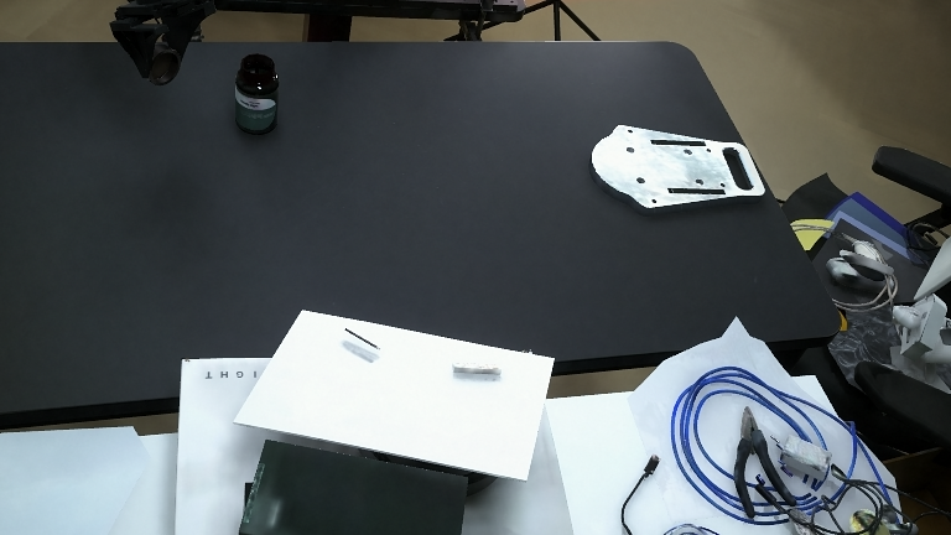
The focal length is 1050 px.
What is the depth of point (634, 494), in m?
1.33
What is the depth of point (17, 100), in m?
1.55
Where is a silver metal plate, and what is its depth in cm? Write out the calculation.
Location: (701, 171)
Endpoints: (588, 163), (765, 191)
Size in the image = sqrt((765 - 588)^2 + (191 - 163)^2) = 179 px
Actual size ≈ 29.3 cm
Distance from the camera = focal length * actual size / size in the image = 1050 * 29.3 / 179 = 171.9 cm
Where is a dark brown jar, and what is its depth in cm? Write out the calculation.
Location: (263, 84)
Endpoints: (256, 53), (256, 134)
Size in the image = 134 - 53 = 81 px
Actual size ≈ 12.2 cm
Distance from the camera = focal length * actual size / size in the image = 1050 * 12.2 / 81 = 158.1 cm
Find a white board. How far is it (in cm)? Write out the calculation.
Location: (388, 378)
Endpoints: (267, 365), (541, 420)
Size in the image = sqrt((541 - 267)^2 + (420 - 365)^2) = 279 px
Actual size ≈ 30.1 cm
Distance from the camera = focal length * actual size / size in the image = 1050 * 30.1 / 279 = 113.3 cm
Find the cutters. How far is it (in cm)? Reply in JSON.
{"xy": [757, 443], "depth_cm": 139.2}
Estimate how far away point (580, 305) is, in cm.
148.4
